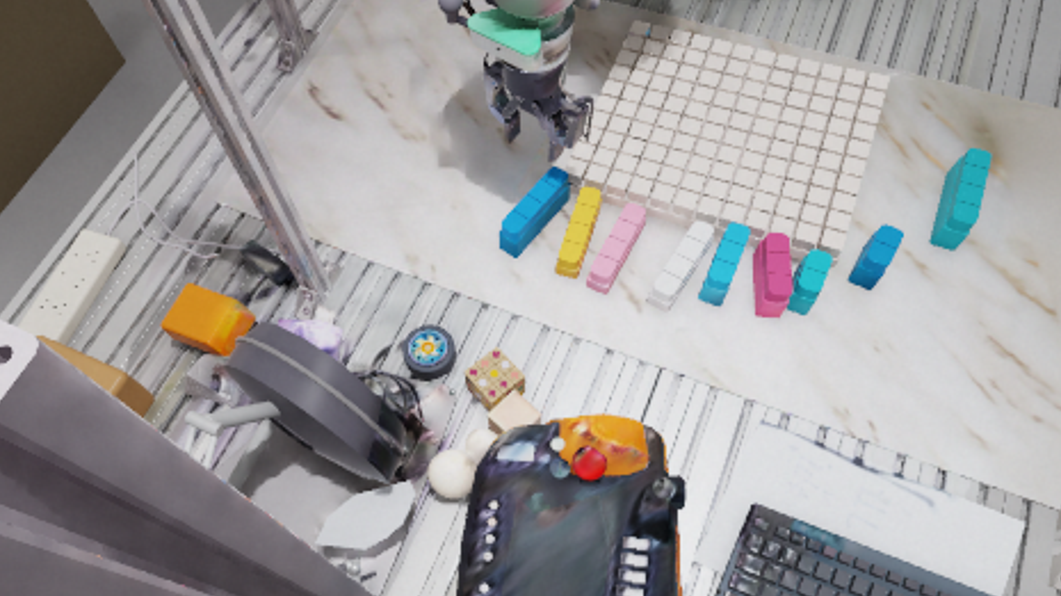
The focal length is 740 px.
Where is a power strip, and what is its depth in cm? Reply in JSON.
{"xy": [65, 313], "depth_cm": 103.4}
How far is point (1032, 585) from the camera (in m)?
0.80
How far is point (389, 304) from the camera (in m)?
1.03
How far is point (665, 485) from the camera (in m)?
0.78
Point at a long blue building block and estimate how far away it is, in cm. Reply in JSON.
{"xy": [530, 218], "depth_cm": 99.5}
